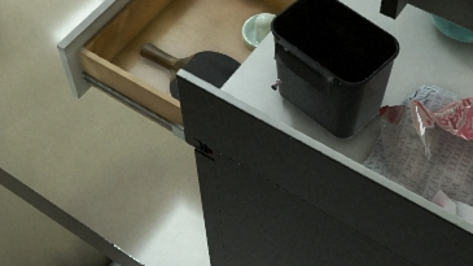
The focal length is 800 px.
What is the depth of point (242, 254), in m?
1.55
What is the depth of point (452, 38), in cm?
145.4
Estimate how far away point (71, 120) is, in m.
2.43
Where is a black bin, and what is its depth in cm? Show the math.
Position in the image: (354, 66)
Edges: (270, 24), (383, 99)
Apparent span = √((383 - 270)² + (99 - 24)²) = 136 px
Actual span ≈ 22.1 cm
Distance from the camera = focal length × actual span / apparent span = 800 × 22.1 / 136 = 130.0 cm
